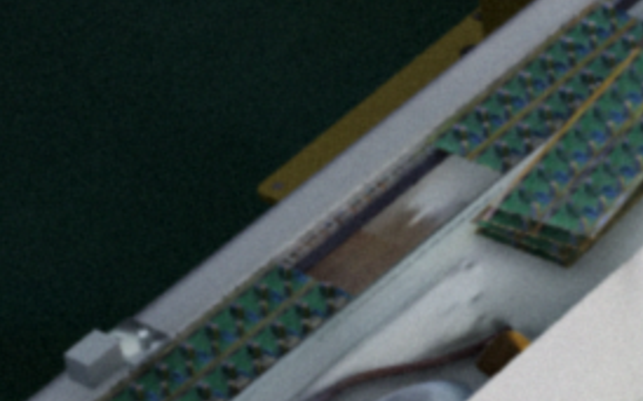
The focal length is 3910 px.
How far is the conveyor located at x=423, y=233 from where the picture was taken? Answer in feet. Just the number. -> 11.0
Let me know the depth of the circuit panel located at x=580, y=179. Answer in feet. Just the number. -> 10.6
Tell me how far into the scene the green circuit board located at x=287, y=306 sits, measured from the camera. Answer in feet. Just the number. -> 10.6
Could you estimate how far the surface at x=606, y=146 is from the camera? Answer in feet. Just the number. -> 10.7
At what distance from the camera does the surface at x=153, y=352 appear? Answer in feet. Just the number. -> 10.5
Checking: how far is the surface at x=210, y=125 from my camera right now? Answer in feet. Just the number. -> 15.5
Is it the surface at x=109, y=198 or the surface at x=306, y=212 that's closer to the camera? -> surface at x=306, y=212
depth from camera for the surface at x=374, y=378
Answer in feet. Just the number. -> 10.3
